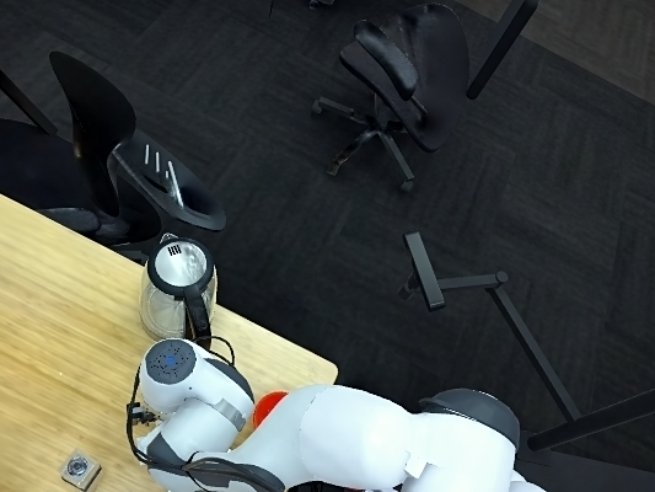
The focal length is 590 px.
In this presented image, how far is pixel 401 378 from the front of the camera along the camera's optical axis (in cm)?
221.0

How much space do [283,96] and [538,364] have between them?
6.112ft

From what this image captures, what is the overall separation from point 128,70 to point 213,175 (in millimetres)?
637

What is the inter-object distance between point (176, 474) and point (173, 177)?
0.971 m

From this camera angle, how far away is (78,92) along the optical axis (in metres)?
1.495

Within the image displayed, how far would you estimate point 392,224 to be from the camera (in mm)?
2543

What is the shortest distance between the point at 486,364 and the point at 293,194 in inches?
41.25

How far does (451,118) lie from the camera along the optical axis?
89.01 inches

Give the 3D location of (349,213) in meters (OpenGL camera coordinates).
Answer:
(0.095, 0.139, -2.514)

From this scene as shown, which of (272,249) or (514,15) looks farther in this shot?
(272,249)

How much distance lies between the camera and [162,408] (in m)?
0.911

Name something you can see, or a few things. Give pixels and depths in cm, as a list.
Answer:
- office chair [111, 134]: 154.8 cm
- clear glass electric kettle [186, 266]: 109.0 cm

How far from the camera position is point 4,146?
1734 mm

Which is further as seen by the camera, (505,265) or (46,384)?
(505,265)

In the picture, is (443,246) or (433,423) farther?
(443,246)

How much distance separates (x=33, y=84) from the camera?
243.2 cm

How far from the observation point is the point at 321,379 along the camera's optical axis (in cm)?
130.7

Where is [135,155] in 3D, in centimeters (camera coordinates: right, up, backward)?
(-52.2, 24.6, -161.3)
